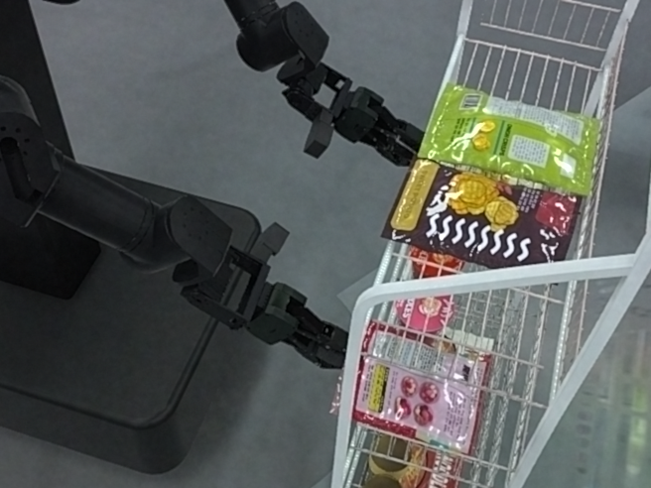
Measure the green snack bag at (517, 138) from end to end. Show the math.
True size ≈ 24.1 cm
Edge pixels: (431, 119), (594, 156)
Apparent size = √((594 - 431)² + (156 - 119)²) = 167 px
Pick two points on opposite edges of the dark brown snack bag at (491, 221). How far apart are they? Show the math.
True size ≈ 24.2 cm
Edge pixels: (396, 197), (570, 241)
Apparent size = √((570 - 396)² + (241 - 197)²) = 179 px
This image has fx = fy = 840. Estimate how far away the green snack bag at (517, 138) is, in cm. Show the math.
Distance from the camera = focal length × true size / apparent size = 840 × 24.1 / 167 = 121.2 cm
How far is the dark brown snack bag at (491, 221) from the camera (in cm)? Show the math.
Distance from the camera = focal length × true size / apparent size = 840 × 24.2 / 179 = 113.6 cm
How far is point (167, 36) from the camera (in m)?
2.705
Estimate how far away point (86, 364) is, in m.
1.635
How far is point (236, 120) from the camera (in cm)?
249.6
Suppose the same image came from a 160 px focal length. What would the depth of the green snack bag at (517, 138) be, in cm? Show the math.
Distance from the camera = focal length × true size / apparent size = 160 × 24.1 / 167 = 23.1 cm
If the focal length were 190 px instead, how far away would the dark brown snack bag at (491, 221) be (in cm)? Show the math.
Distance from the camera = focal length × true size / apparent size = 190 × 24.2 / 179 = 25.7 cm
